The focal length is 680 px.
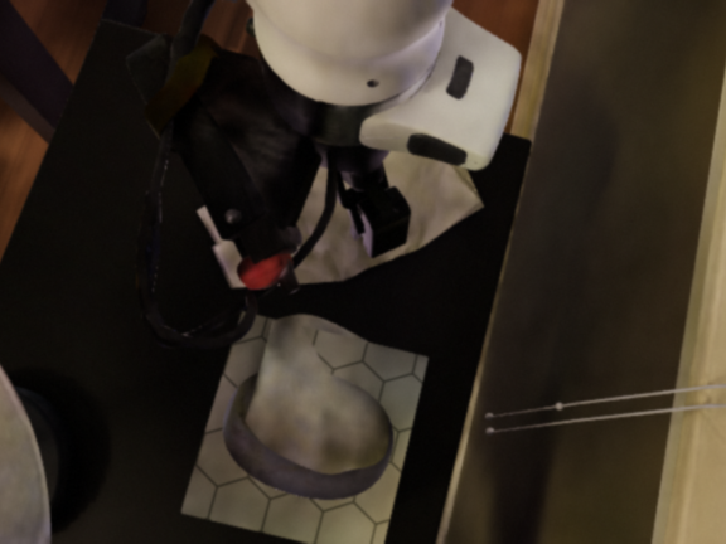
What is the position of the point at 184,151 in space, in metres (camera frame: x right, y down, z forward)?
(-0.090, -0.061, 0.345)

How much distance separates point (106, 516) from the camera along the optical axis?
0.475 meters

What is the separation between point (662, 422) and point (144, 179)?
413 mm

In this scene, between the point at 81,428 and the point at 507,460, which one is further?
the point at 507,460

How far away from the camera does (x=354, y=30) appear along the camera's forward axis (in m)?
0.244

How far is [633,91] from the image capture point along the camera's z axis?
681mm

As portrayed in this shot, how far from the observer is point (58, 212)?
0.520 metres

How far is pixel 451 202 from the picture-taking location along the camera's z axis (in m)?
0.528

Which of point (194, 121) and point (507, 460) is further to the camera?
point (507, 460)

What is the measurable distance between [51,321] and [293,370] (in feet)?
0.772

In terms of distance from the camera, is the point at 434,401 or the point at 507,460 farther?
the point at 507,460

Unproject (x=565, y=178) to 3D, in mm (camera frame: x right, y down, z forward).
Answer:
(261, -121, 866)

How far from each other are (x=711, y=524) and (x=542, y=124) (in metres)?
0.892

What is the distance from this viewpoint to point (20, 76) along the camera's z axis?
907mm

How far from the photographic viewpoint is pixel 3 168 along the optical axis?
1210mm

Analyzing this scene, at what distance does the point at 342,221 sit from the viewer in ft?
1.686

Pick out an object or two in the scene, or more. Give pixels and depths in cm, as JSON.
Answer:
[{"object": "patterned tissue box", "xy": [276, 416], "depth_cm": 36.1}]

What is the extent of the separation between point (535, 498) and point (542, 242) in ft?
1.192
